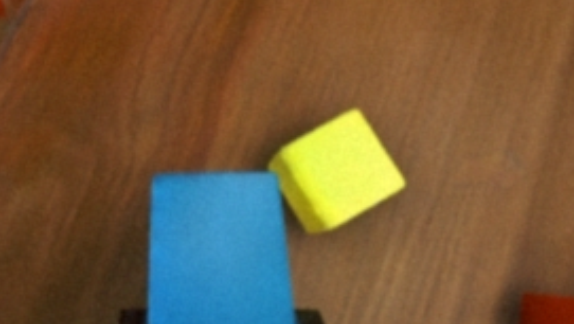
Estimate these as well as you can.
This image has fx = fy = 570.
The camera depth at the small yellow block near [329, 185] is 18 cm.
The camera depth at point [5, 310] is 18 cm.
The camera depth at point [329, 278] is 20 cm.
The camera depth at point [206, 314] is 11 cm.
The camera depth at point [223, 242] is 12 cm.
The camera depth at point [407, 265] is 21 cm.
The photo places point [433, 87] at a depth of 22 cm.
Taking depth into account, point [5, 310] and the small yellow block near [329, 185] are 12 cm apart.
